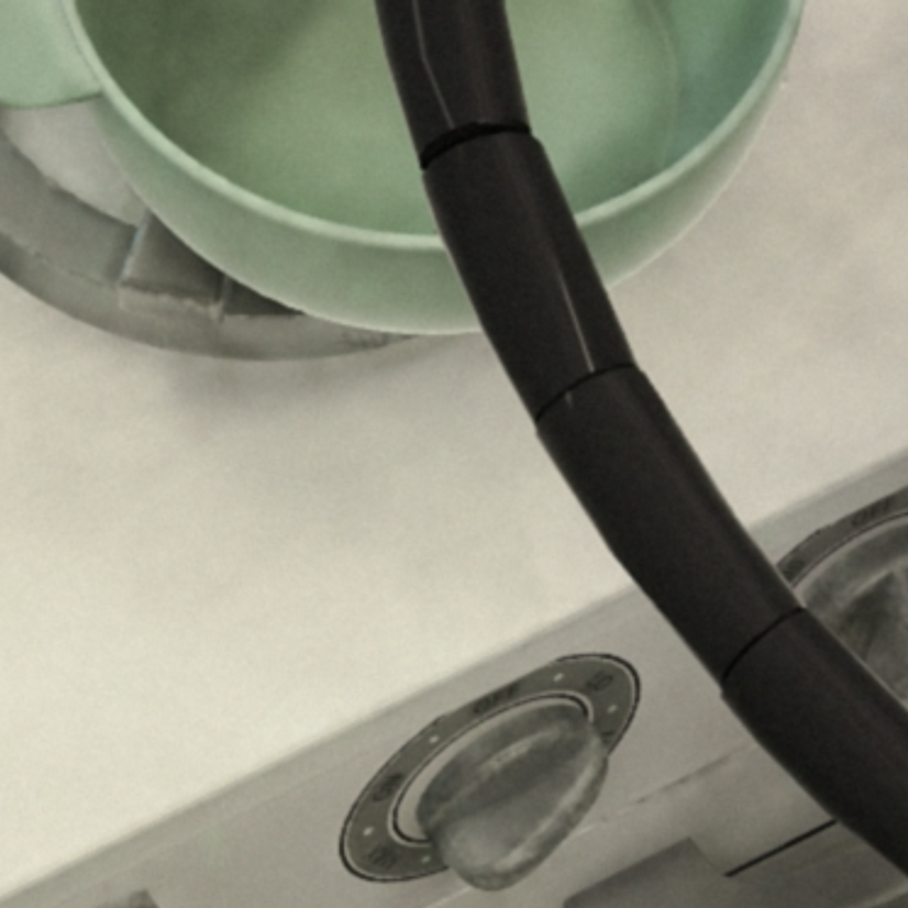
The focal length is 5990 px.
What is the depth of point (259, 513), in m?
0.980
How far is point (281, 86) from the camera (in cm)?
97.9
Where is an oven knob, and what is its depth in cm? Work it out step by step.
Location: (504, 804)
Opposite edges: (444, 862), (588, 718)
Size in pixels = sqrt((588 - 444)^2 + (862 - 718)^2) = 204 px
Physical size ≈ 3.4 cm
Distance from the camera = focal length * physical size / size in pixels = 5990 * 3.4 / 204 = 99.8 cm
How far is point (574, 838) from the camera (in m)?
1.055
